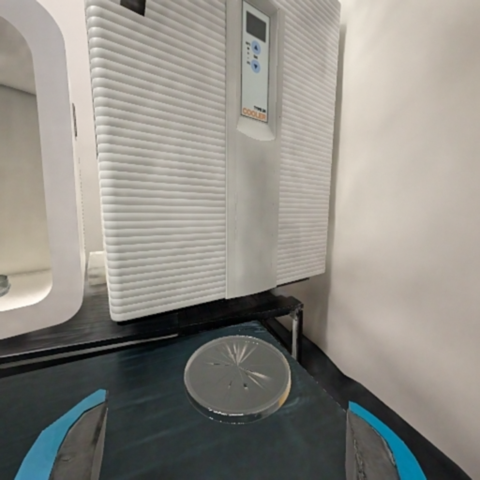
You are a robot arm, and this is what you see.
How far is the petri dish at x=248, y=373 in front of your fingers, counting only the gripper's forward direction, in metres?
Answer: 0.072 metres
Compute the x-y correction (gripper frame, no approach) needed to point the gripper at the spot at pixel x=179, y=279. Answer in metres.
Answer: left: 0.062 metres / up: 0.043 metres
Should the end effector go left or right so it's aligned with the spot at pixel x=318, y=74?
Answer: right
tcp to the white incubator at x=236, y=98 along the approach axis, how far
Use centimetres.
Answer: 13.8 centimetres
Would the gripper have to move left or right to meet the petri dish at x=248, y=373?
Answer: right
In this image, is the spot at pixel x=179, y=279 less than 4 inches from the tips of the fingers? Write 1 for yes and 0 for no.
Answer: 0
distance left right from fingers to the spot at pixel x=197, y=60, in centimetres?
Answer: left: 3.9 centimetres
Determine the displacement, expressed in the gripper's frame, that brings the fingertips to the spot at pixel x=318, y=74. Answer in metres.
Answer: right: 0.121 metres / up: 0.330 metres / forward: 0.215 metres
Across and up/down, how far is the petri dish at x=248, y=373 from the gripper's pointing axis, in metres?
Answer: right: 0.012 metres / down: 0.030 metres
